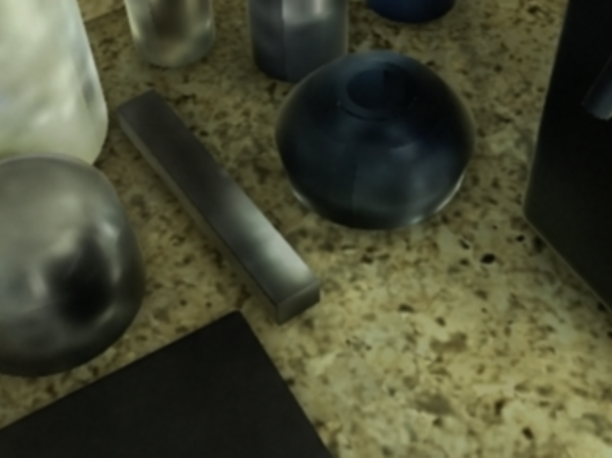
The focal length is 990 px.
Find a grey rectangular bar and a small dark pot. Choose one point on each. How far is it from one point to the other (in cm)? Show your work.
Grey rectangular bar: pixel (193, 175), depth ≈ 61.2 cm
Small dark pot: pixel (416, 136), depth ≈ 57.2 cm
Offset across the image ≈ 13.4 cm
Depth offset = 61.2 − 57.2 = 4.0 cm
Total distance = √(offset across the image² + depth offset²) = √(13.4² + 4.0²) = 14.0 cm
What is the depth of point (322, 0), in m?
0.64
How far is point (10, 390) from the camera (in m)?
0.55
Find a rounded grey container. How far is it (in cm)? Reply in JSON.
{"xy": [15, 266], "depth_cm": 51.4}
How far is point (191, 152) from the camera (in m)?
0.62
